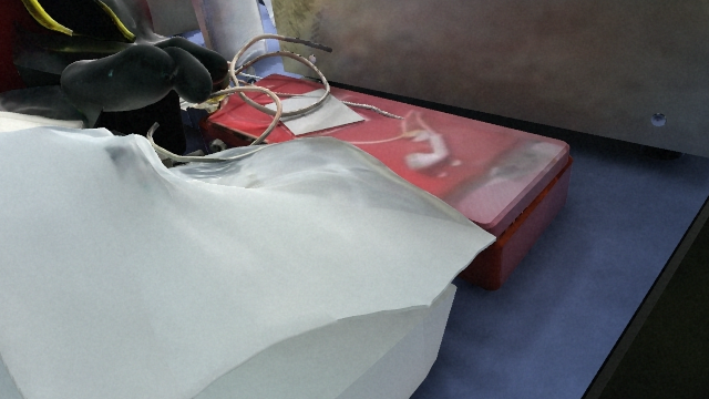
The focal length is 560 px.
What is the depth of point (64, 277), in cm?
11.7
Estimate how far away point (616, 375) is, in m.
1.021
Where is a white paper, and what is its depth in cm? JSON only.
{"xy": [328, 114], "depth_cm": 29.8}
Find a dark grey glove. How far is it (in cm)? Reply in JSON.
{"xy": [127, 73], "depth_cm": 28.3}
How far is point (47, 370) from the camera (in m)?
0.105
